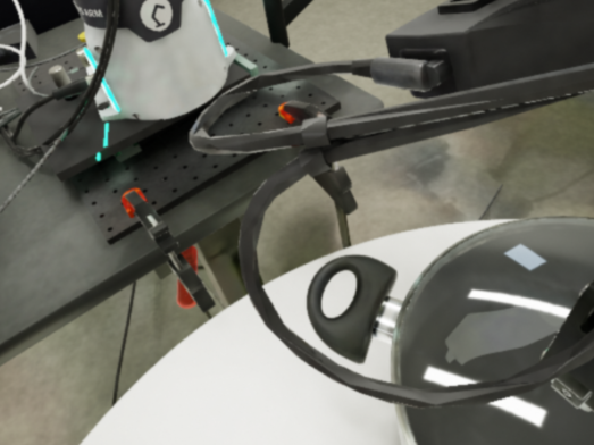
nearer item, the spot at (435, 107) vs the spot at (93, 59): The spot at (435, 107).
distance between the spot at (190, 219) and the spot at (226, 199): 43 mm.
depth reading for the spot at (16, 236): 505 mm.
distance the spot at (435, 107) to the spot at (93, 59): 486 mm.
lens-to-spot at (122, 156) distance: 545 mm.
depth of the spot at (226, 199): 492 mm.
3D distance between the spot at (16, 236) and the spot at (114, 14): 258 mm.
